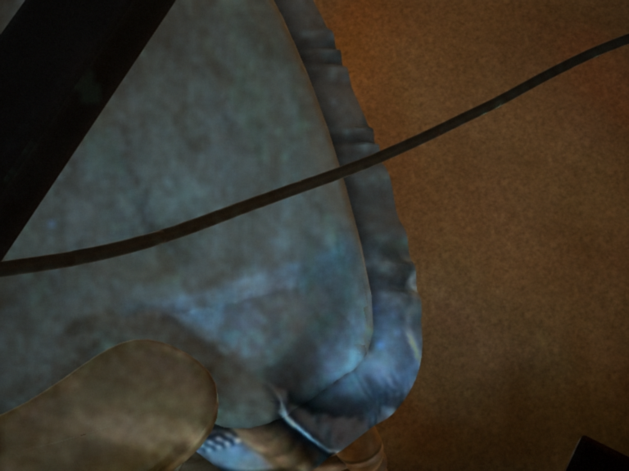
Question: How much farther from the viewer is the spot at <200, 174> than the spot at <203, 418>? Roughly is fine.
Answer: Something like 0.28 m.

Question: Along the viewing direction, how far away is the spot at <55, 20>? Roughly is fine.
Answer: Somewhere near 0.25 m.

Question: Length of the straight line joining the spot at <203, 418> and the spot at <55, 20>? Roughly is fine.
Answer: About 0.30 m apart.

Question: depth from camera for the spot at <120, 349>
Roughly is fine.
Answer: 0.53 m or so.

Question: At what distance from the camera does the spot at <256, 69> appear? Roughly is fine.
Answer: 0.82 m or so.

